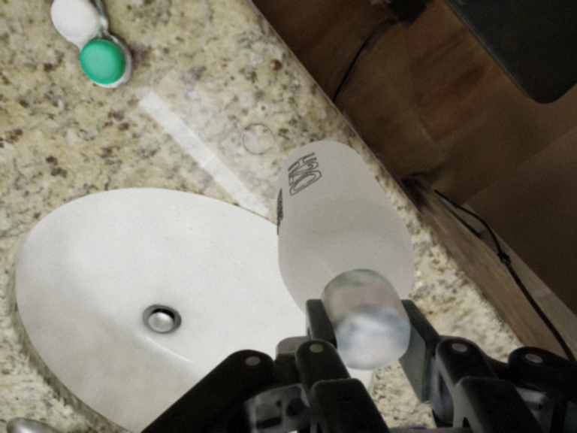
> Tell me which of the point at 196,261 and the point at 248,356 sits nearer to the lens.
That would be the point at 248,356.
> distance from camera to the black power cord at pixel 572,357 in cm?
About 57.1 cm from the camera.
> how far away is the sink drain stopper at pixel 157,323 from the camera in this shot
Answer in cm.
The camera is 60.5 cm from the sink drain stopper at pixel 157,323.
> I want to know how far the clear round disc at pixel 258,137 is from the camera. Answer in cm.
About 33.6 cm.
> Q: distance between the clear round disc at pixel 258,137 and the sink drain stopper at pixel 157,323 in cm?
Estimated: 38.7 cm.
